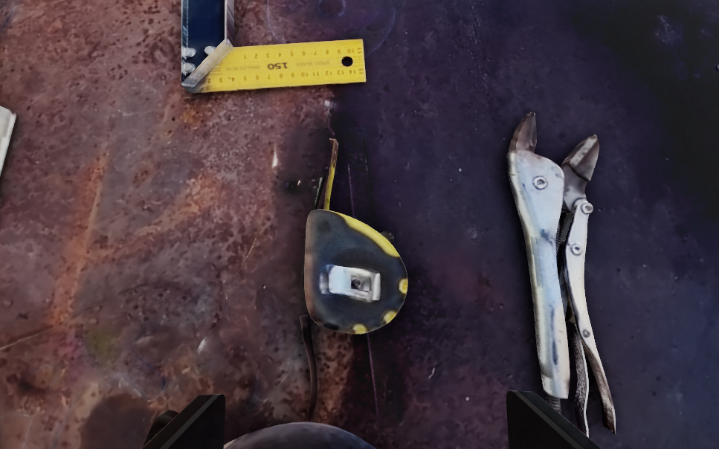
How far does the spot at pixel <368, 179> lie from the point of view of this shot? I'd estimate 215 mm.
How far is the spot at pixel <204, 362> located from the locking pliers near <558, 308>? Close to 252 mm.
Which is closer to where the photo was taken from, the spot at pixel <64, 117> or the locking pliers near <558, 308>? The locking pliers near <558, 308> are nearer.
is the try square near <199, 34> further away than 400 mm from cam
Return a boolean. False
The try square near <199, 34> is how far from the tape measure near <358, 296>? 247 mm
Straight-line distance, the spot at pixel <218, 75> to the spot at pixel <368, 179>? It comes to 151 mm.
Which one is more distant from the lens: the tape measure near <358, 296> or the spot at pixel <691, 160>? That would be the spot at pixel <691, 160>.
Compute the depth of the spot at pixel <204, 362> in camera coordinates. About 198 mm from the camera.
